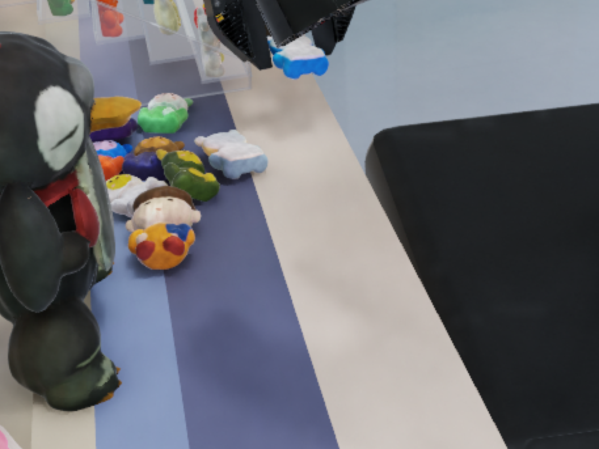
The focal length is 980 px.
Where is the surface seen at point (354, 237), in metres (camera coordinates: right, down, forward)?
(0.037, 0.009, 0.657)

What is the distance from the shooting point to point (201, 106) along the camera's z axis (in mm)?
838

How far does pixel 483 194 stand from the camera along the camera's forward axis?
40.40 inches

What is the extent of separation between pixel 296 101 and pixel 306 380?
1.137ft

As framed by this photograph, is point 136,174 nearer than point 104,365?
No

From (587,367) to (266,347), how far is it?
0.343 m

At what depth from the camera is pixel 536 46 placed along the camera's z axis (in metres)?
1.925

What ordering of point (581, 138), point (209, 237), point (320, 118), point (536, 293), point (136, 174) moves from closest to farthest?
point (209, 237)
point (136, 174)
point (320, 118)
point (536, 293)
point (581, 138)

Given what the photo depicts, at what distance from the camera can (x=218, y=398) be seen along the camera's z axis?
1.759ft

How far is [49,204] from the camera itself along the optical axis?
509 mm

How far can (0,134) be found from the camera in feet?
1.564

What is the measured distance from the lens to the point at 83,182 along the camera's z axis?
20.74 inches

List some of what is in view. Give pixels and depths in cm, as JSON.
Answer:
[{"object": "bear figurine", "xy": [224, 156], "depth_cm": 72.1}, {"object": "brown haired figurine", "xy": [169, 224], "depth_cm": 64.4}]

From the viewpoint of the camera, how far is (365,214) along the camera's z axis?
2.232 feet

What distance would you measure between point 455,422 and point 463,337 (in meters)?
0.341

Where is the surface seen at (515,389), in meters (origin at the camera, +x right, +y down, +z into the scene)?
(0.171, 0.131, 0.782)

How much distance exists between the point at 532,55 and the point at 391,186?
36.83 inches

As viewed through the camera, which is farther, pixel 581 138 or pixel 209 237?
pixel 581 138
